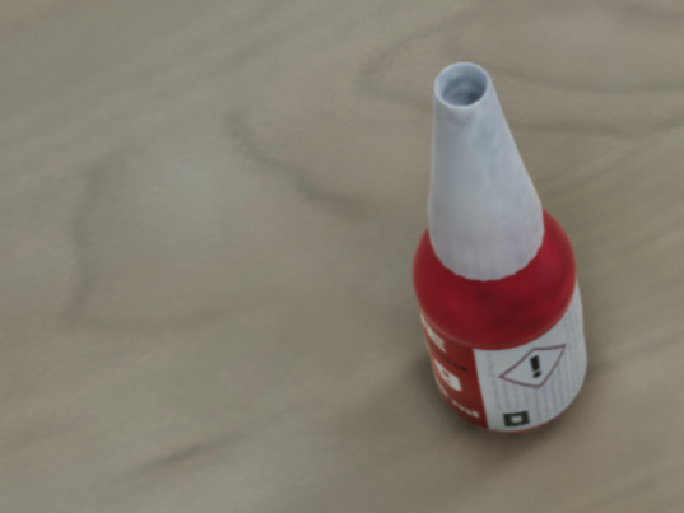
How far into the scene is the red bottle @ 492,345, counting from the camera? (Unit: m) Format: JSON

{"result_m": 0.377}

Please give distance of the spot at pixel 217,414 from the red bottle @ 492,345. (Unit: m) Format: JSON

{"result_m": 0.063}

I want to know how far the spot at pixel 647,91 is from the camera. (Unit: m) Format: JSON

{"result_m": 0.441}

